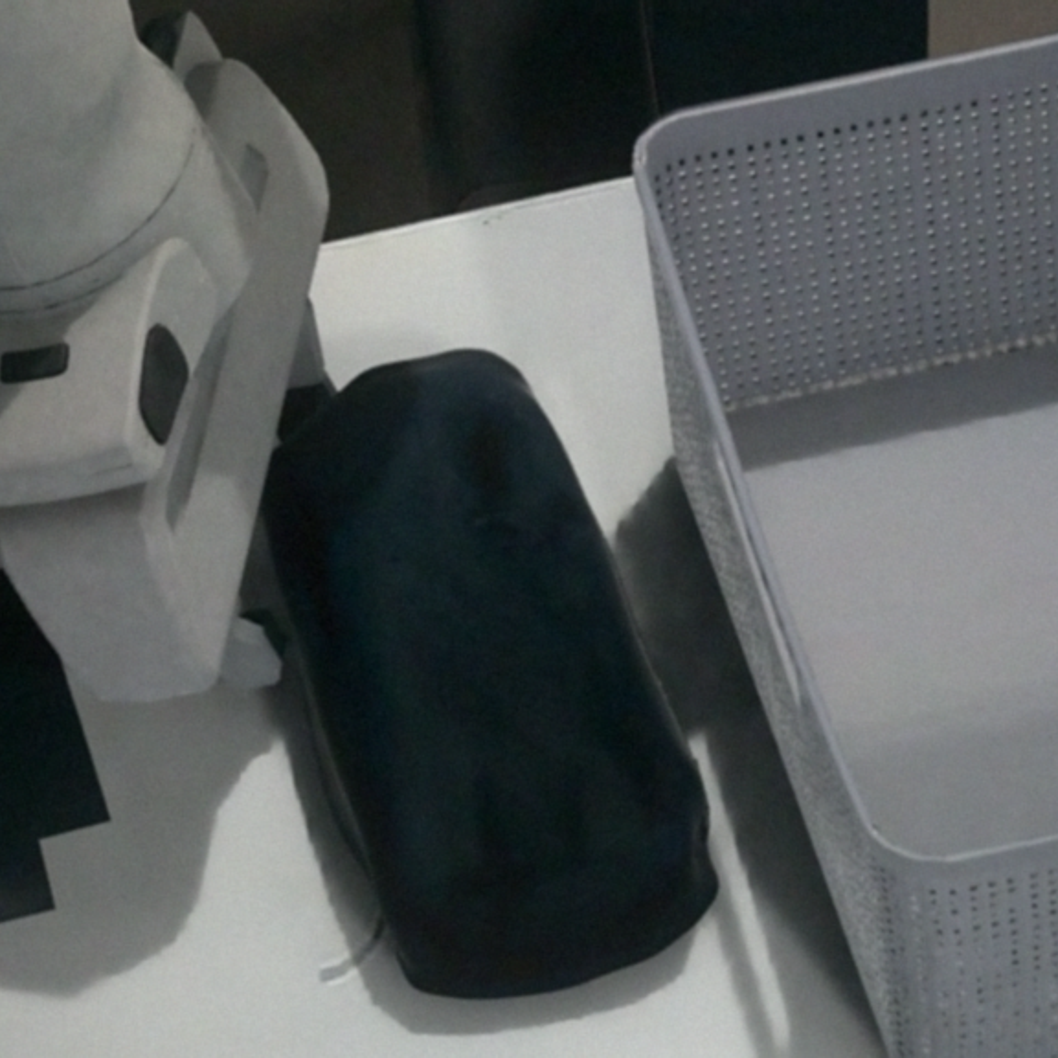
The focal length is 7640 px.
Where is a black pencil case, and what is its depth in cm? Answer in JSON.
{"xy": [452, 750], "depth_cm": 216.0}
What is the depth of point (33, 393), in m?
2.12
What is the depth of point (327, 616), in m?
2.20
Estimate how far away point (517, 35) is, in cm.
268.3
